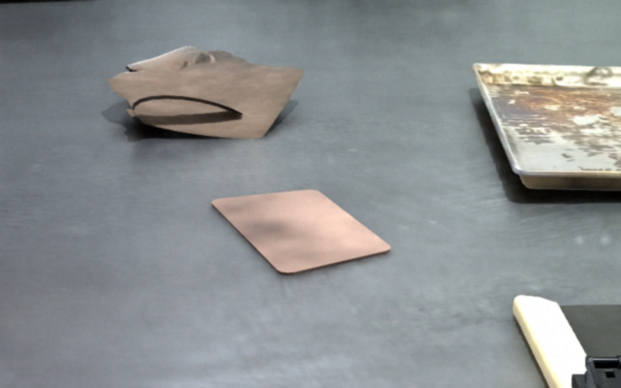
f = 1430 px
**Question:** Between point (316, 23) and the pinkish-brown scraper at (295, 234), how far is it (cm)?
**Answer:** 67.3

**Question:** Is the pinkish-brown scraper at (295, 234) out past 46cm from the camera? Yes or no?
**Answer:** yes

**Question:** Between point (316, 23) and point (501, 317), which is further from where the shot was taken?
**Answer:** point (316, 23)

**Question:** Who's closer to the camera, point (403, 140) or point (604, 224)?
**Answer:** point (604, 224)

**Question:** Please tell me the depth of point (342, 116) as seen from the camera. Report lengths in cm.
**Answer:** 128.5

